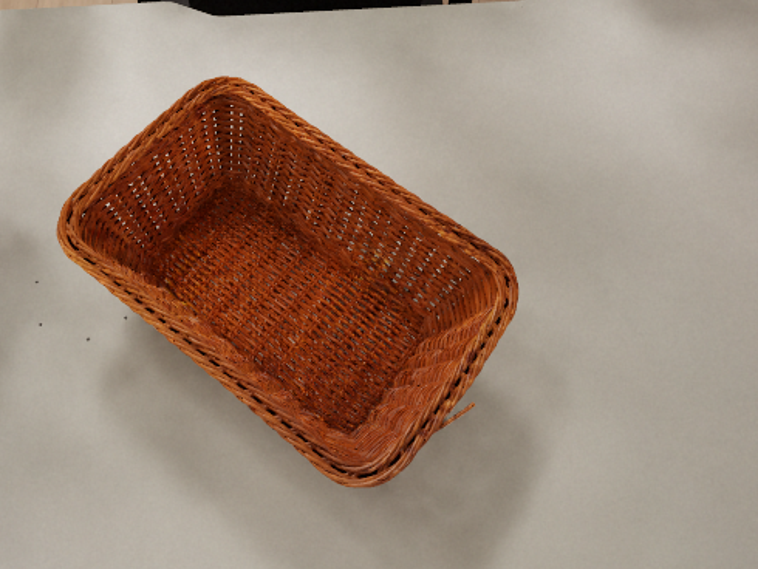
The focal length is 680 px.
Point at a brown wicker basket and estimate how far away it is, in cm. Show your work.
Pixel: (392, 419)
Edge pixels: (208, 375), (381, 172)
Size in pixels = √((381 − 208)² + (375 − 172)²) = 267 px
Physical size ≈ 19.5 cm
Depth = focal length × physical size ÷ size in pixels = 680 × 19.5 ÷ 267 = 49.7 cm
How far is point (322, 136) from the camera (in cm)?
51.5
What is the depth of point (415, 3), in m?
1.132
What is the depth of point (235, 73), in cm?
66.4
